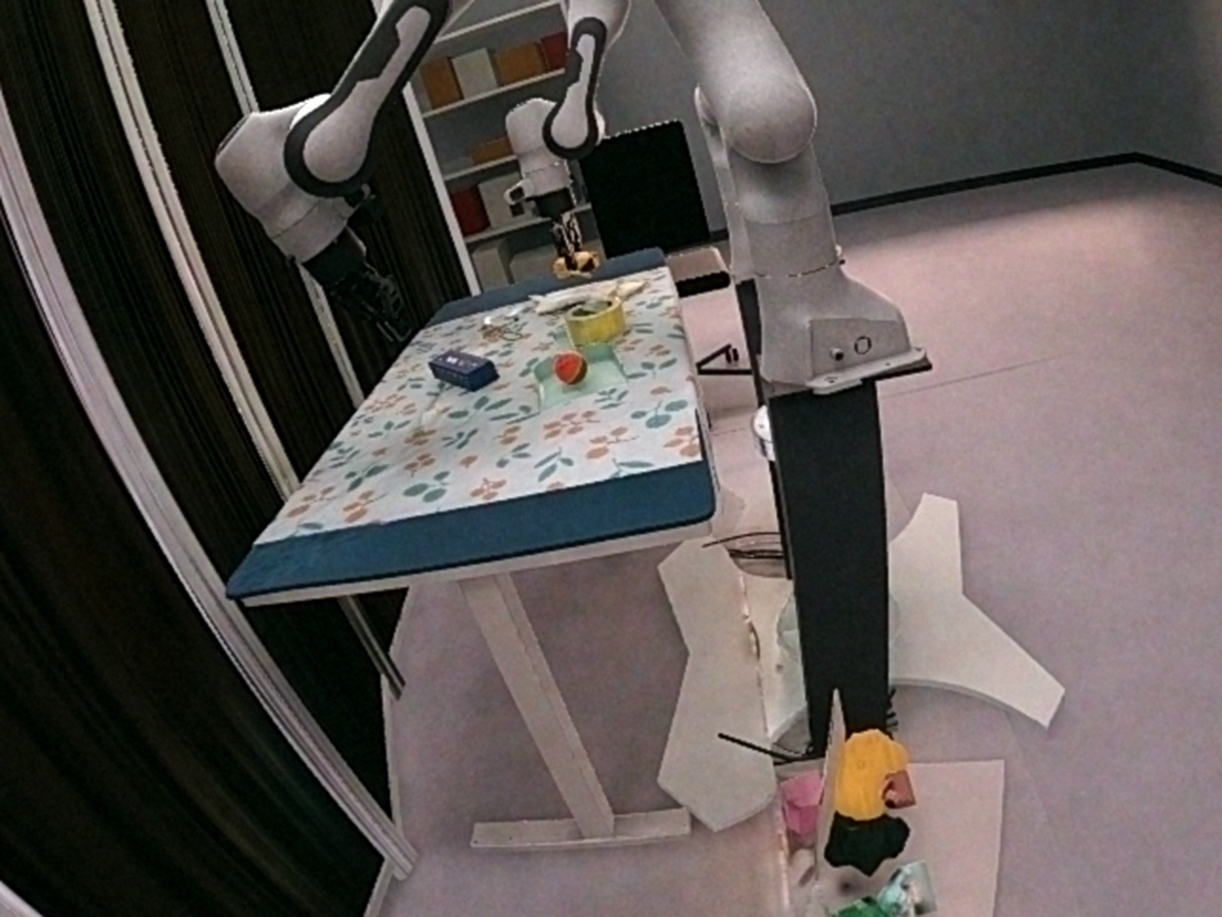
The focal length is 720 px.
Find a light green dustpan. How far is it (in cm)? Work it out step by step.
Location: (601, 364)
Edge pixels: (532, 378), (614, 350)
Apparent size = sqrt((614 - 532)^2 + (378 - 350)^2) = 87 px
Real size: about 13.7 cm
Distance from the camera = focal length * real size / apparent size = 720 * 13.7 / 87 = 113.4 cm
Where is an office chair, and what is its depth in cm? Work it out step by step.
Location: (643, 209)
Edge pixels: (591, 204), (697, 178)
Apparent size = sqrt((697 - 591)^2 + (204 - 178)^2) = 109 px
Real size: about 41.3 cm
Distance from the camera = focal length * real size / apparent size = 720 * 41.3 / 109 = 272.8 cm
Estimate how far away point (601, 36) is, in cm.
111.4
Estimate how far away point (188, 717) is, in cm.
80.4
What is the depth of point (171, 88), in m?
1.233
